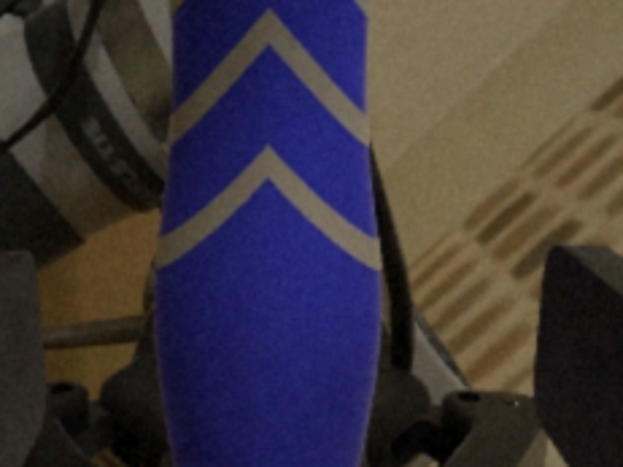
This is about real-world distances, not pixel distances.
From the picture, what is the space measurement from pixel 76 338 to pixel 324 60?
197 mm

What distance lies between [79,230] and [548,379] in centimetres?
29.1

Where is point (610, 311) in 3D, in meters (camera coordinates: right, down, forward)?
(0.028, 0.007, 0.081)

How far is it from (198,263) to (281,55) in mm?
26

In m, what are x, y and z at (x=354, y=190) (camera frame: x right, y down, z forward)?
(0.005, -0.005, 0.099)

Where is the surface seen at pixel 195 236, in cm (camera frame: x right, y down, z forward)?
(-1.4, 0.0, 9.7)

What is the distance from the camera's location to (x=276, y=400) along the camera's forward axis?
101 mm

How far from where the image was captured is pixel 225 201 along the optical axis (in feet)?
0.31

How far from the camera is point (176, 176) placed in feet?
0.32

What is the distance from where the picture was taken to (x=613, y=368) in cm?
8.1

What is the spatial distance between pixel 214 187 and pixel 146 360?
13.5cm

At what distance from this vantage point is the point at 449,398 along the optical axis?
0.20 meters

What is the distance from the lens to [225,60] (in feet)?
0.30

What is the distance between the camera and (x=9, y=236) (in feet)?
1.11

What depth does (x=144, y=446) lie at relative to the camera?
0.19 meters

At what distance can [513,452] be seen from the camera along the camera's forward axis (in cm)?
17.6
